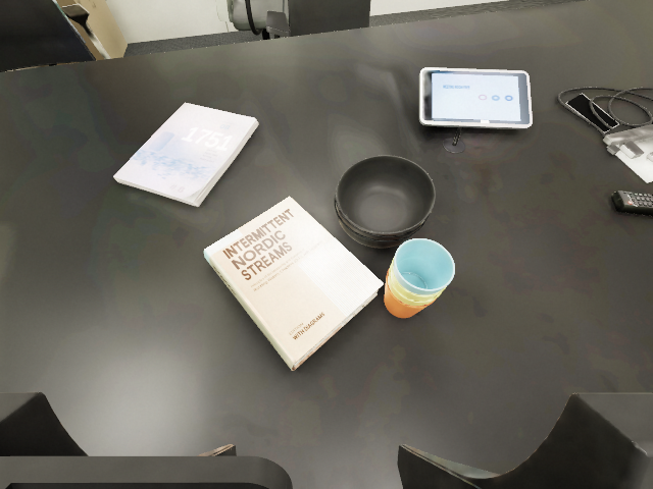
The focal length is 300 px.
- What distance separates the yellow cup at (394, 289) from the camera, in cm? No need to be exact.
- 41 cm
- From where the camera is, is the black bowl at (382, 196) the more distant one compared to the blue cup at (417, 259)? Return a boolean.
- True
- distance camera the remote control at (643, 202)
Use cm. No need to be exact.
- 60 cm
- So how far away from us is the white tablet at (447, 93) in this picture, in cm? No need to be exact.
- 72 cm
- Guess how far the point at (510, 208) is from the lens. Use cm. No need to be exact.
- 61 cm
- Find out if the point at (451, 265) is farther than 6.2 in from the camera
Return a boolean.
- True
